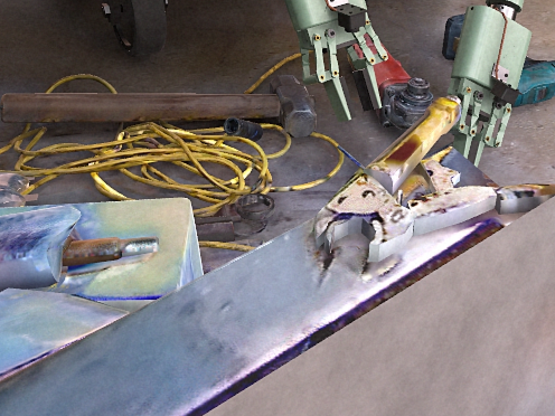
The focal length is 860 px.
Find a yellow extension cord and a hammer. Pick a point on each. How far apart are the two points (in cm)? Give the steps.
Yellow extension cord: pixel (181, 148), depth: about 105.1 cm
Hammer: pixel (101, 107), depth: about 106.7 cm
Gap in the image plane: about 11.5 cm
Depth gap = 106.7 - 105.1 = 1.6 cm
Straight-line distance = sqrt(gap in the image plane^2 + depth gap^2) = sqrt(11.5^2 + 1.6^2) = 11.6 cm
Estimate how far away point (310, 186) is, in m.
1.03
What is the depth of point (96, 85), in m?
1.23
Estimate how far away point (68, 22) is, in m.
1.41
